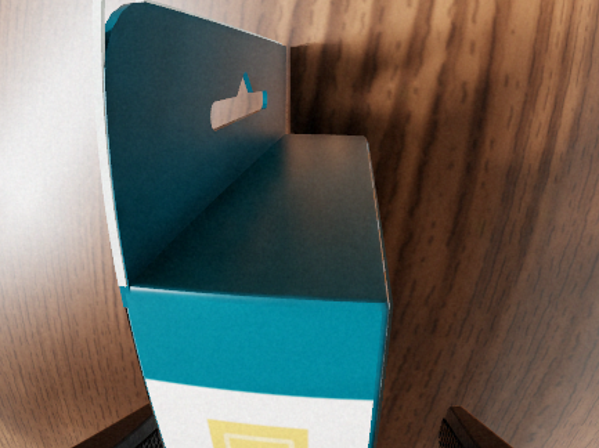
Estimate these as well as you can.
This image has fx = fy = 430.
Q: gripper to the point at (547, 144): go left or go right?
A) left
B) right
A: B) right
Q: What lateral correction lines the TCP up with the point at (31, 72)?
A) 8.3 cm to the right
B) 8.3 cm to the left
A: B) 8.3 cm to the left
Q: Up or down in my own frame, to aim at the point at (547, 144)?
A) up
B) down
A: A) up
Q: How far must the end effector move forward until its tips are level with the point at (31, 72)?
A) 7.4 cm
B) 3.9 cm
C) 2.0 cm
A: B) 3.9 cm
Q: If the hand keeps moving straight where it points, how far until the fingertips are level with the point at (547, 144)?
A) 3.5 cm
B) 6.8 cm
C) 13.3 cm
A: A) 3.5 cm
